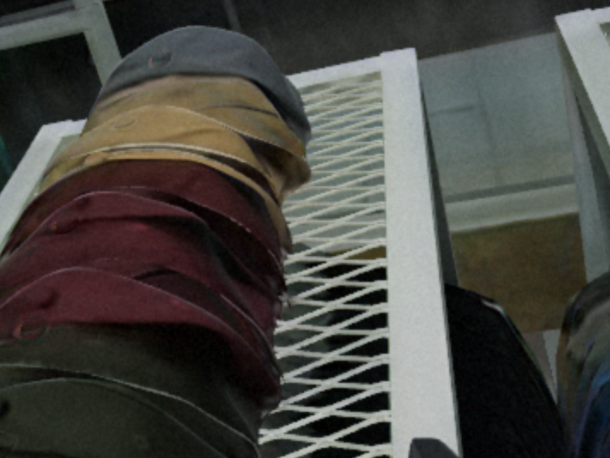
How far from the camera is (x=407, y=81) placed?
0.92 metres

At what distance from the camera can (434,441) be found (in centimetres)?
10.4

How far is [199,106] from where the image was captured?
3.011 ft

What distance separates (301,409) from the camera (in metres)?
0.57

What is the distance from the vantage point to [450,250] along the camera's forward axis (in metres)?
1.06

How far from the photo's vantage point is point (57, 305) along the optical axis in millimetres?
510

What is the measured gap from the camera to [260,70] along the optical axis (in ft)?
2.63

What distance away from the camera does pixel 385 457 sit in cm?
81.0
